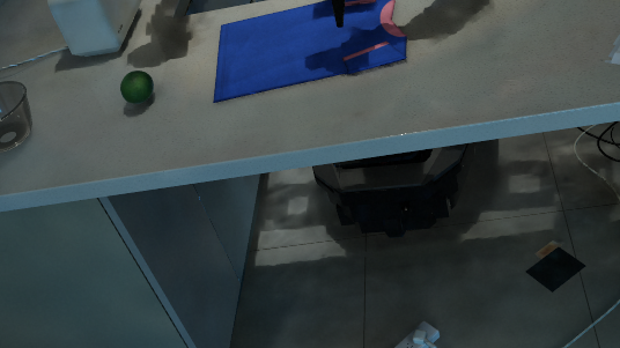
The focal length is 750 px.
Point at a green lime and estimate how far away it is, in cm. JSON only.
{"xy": [140, 91], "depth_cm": 154.7}
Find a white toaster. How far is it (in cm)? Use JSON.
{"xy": [93, 9], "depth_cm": 170.1}
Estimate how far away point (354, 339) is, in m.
2.050
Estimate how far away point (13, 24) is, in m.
2.039
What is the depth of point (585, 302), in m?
1.978
